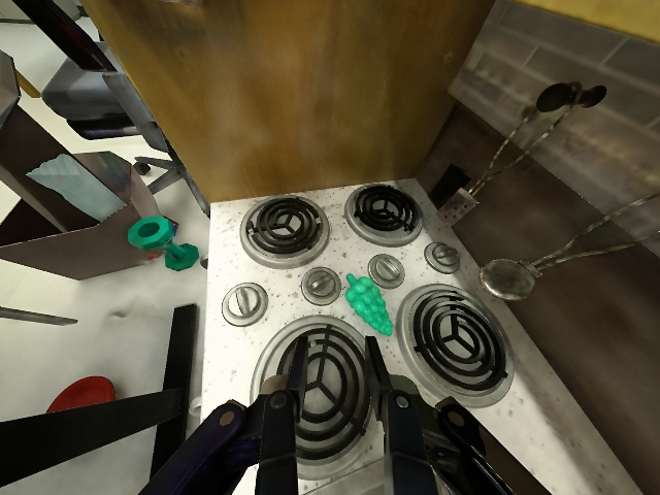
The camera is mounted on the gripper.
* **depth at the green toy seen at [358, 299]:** 21.9 centimetres.
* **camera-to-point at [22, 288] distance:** 74.0 centimetres.
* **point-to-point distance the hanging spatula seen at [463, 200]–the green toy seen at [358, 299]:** 17.4 centimetres.
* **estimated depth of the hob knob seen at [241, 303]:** 21.4 centimetres.
